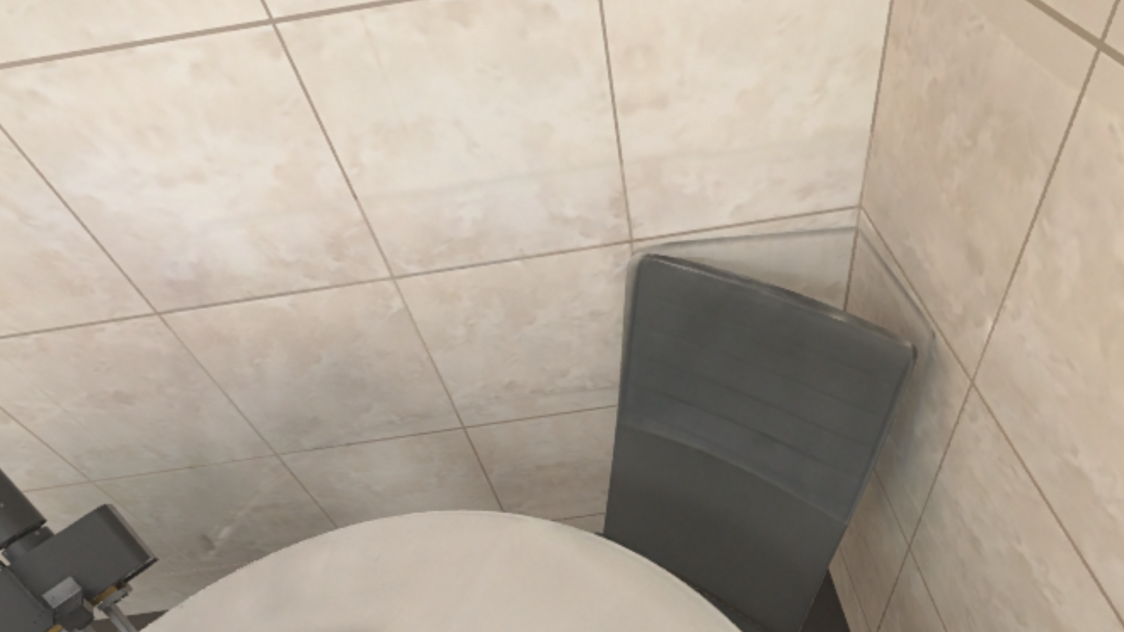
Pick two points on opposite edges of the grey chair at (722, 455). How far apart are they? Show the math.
True size ≈ 40.2 cm
Edge pixels: (616, 411), (854, 510)
Apparent size = √((854 − 616)² + (510 − 411)²) = 258 px
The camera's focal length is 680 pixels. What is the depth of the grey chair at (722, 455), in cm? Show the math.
Distance = focal length × true size / apparent size = 680 × 40.2 / 258 = 106.0 cm
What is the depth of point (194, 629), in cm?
86.9
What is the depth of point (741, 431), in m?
1.022
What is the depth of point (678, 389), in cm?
106.4
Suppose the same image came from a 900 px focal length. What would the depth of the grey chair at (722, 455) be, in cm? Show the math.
Distance = focal length × true size / apparent size = 900 × 40.2 / 258 = 140.2 cm
